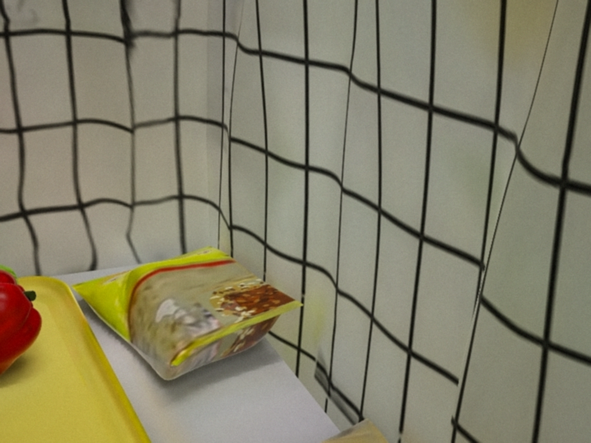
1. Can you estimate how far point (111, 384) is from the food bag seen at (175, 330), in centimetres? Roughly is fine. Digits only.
6
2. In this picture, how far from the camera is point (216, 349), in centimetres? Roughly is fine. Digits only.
66
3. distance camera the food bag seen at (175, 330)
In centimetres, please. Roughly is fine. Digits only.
64
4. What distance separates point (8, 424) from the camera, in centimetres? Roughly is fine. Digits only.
59
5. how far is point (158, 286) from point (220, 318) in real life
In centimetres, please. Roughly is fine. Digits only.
7
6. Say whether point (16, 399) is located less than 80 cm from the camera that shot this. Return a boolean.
true
